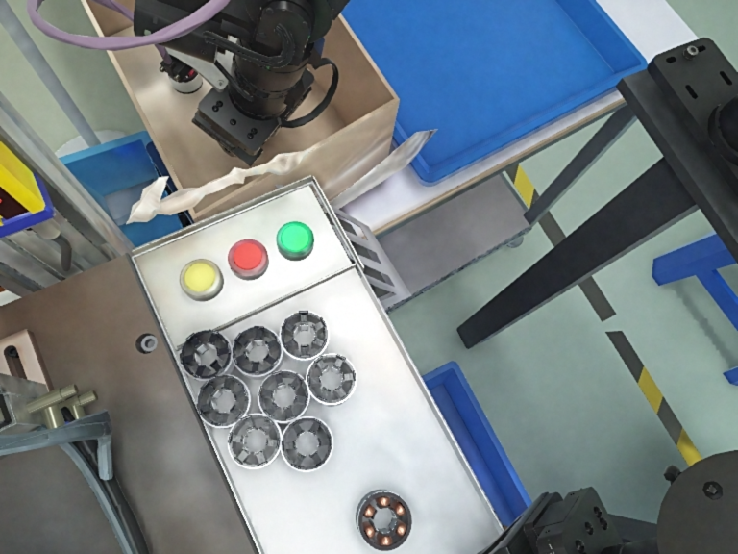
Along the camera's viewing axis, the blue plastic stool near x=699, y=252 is 1.228 m out.
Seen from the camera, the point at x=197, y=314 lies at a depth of 0.391 m.
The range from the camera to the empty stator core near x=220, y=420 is 0.351 m.
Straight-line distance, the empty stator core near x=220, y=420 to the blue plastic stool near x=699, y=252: 1.245 m.
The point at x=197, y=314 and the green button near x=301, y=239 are 0.096 m apart.
